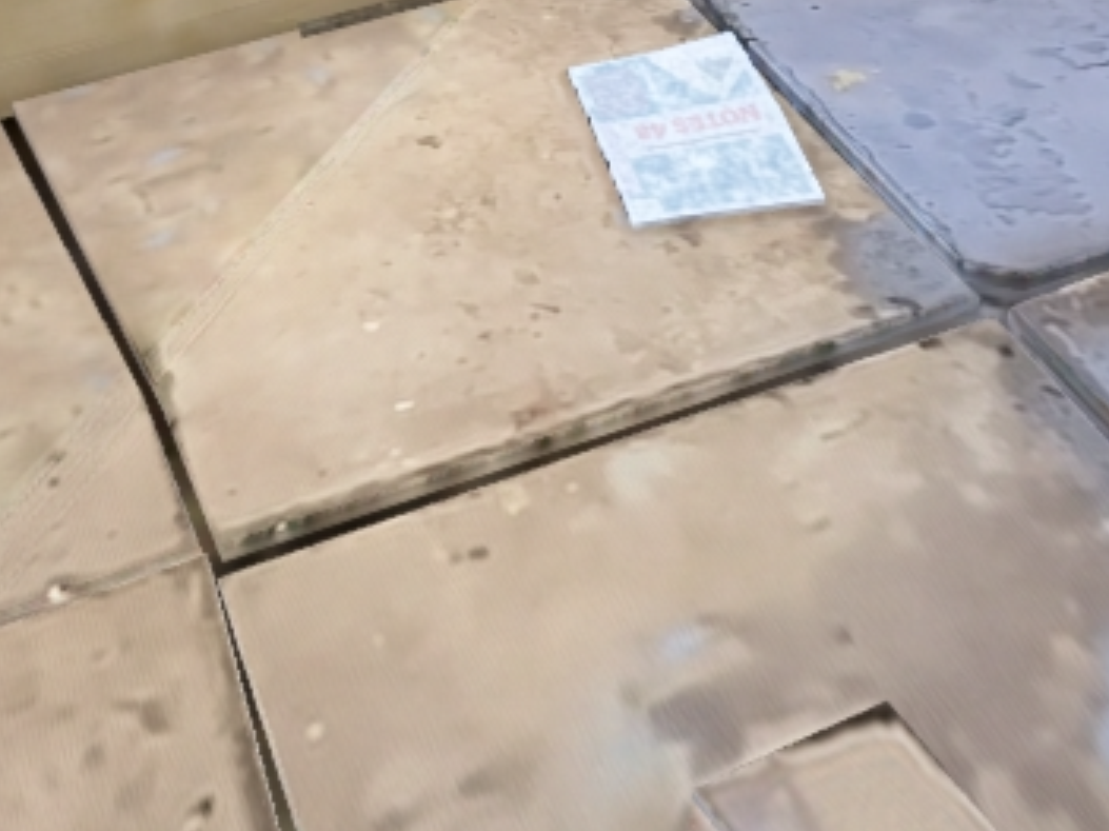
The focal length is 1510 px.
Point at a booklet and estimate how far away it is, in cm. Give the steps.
Pixel: (702, 109)
Edge pixels: (604, 157), (783, 116)
Size in the image = sqrt((783 - 604)**2 + (157 - 116)**2) = 184 px
True size ~ 16.6 cm
Distance = focal length * true size / size in the image = 1510 * 16.6 / 184 = 136.2 cm
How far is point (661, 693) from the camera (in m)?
0.906
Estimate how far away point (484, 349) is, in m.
1.155
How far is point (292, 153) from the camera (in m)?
1.383
